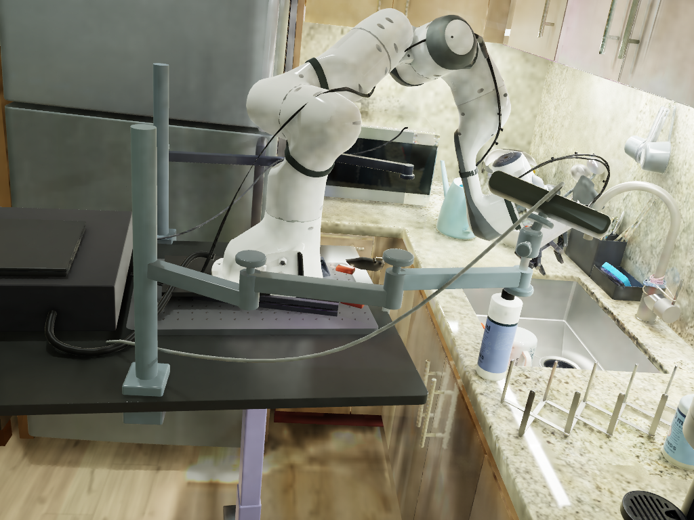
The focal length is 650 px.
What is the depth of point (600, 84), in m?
2.121
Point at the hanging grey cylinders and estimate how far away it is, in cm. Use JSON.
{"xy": [658, 152], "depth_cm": 167.6}
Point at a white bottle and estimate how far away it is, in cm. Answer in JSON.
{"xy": [493, 342], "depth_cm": 130.3}
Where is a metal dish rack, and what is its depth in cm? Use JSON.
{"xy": [526, 420], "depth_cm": 115.9}
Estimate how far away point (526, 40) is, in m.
2.016
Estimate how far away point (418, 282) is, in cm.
86.7
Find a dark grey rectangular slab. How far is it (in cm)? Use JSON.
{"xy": [55, 252], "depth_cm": 116.3}
